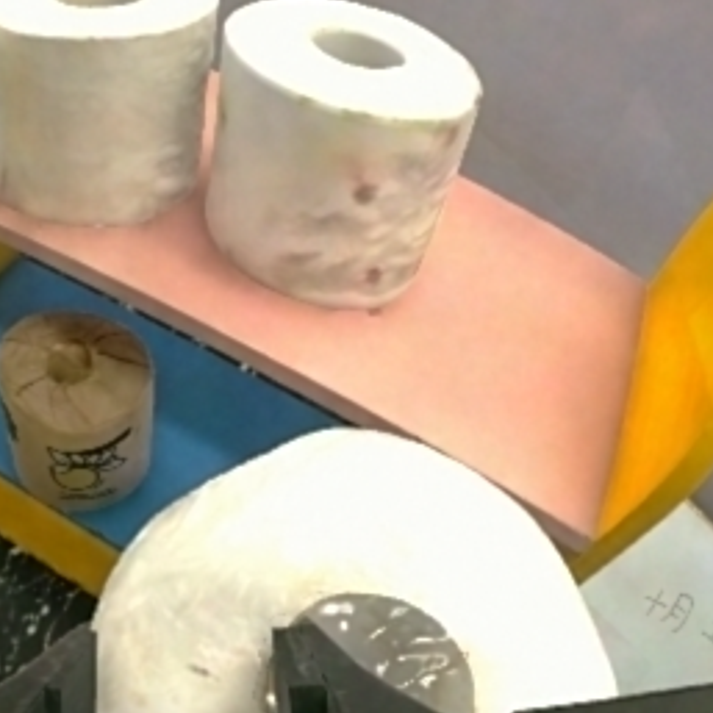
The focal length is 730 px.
From where this photo was taken, how far away is the white roll at pixel column 378, row 92?
10.4 inches

What's the distance to point column 192, row 104 from the camera position?
12.3 inches

Estimate depth: point column 473, row 95.
11.3 inches

In this image, which is closer: point column 165, row 309 or point column 539, row 592?
point column 539, row 592

Point column 534, row 287 is how far from the camera?
15.0 inches

Please compute the straight-line distance between point column 539, row 592 and the white roll at pixel column 378, row 92.
7.6 inches

